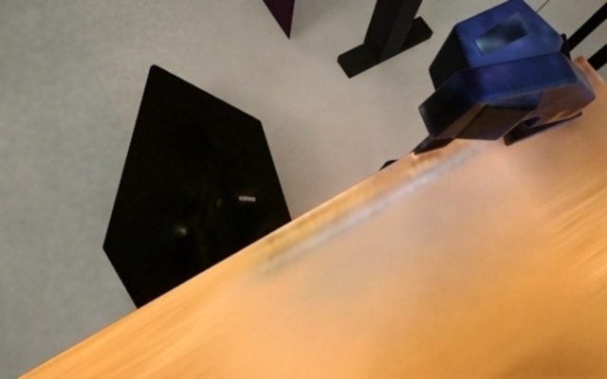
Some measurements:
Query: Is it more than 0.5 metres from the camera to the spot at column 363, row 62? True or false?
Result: True.
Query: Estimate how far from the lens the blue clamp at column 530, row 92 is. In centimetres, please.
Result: 18.0 centimetres.
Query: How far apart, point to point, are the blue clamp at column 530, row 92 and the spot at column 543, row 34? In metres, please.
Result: 0.034 metres.
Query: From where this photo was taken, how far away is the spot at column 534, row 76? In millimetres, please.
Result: 181 millimetres.
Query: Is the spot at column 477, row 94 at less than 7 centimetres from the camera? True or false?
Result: False.
